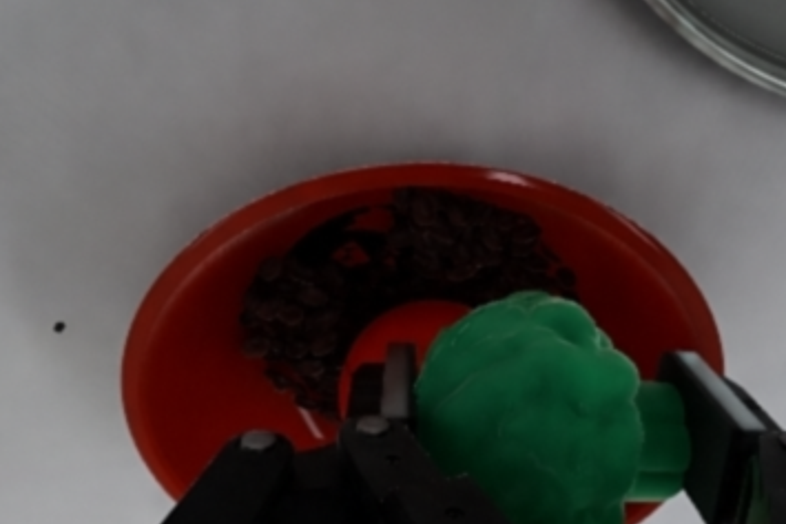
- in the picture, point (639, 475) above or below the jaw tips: Below.
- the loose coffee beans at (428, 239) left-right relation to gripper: Left.
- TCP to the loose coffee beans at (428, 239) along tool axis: 2 inches.
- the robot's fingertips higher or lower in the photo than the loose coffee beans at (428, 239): Lower.
